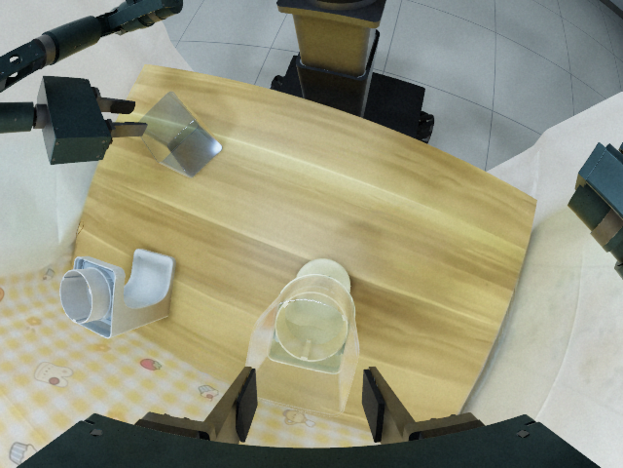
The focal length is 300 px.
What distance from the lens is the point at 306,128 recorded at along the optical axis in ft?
1.856

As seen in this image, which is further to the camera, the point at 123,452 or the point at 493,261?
the point at 493,261

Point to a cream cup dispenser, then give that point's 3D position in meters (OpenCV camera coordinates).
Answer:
[333,267], at (0.039, 0.060, 0.536)

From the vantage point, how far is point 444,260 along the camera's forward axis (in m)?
0.533

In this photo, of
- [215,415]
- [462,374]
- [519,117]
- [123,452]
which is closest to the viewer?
[123,452]

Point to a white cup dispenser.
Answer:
(123, 313)

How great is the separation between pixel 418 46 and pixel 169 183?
1433 mm

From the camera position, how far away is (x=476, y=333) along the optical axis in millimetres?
520

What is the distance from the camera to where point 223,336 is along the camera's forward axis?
1.827 ft

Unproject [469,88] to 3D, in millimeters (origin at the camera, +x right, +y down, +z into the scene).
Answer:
(816, -751, 1276)

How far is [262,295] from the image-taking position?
55.5 cm

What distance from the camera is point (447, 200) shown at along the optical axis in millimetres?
539

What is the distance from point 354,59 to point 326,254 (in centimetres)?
35.1

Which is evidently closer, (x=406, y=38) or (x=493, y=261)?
(x=493, y=261)

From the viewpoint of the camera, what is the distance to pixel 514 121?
1250 mm

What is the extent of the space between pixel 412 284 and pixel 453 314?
108 millimetres

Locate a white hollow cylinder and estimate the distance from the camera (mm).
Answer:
(75,299), 381 mm

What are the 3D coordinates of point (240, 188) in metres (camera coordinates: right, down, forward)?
(-0.137, -0.088, 0.569)

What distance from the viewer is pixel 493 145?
1254mm

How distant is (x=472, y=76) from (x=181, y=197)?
1520 millimetres
